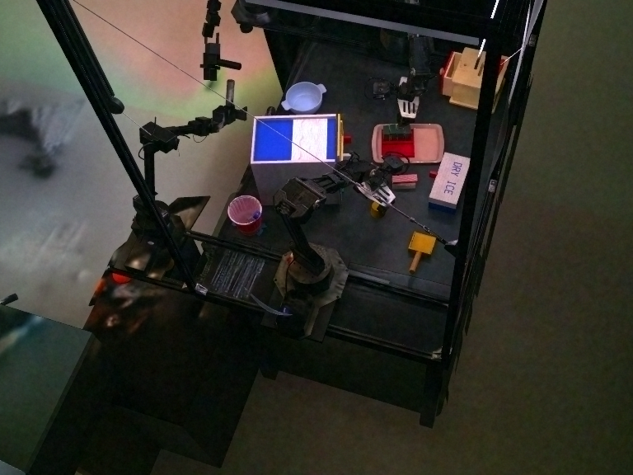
lens-to-light blue bowl at pixel (299, 100) distance - 2.59 metres
depth at the surface at (473, 107) - 2.50 metres
the surface at (232, 87) / the light blue bowl at pixel (299, 100) distance - 0.29 metres
camera depth of the surface at (452, 129) - 2.48 metres
the serving tray at pixel (432, 135) distance to camera - 2.47 metres
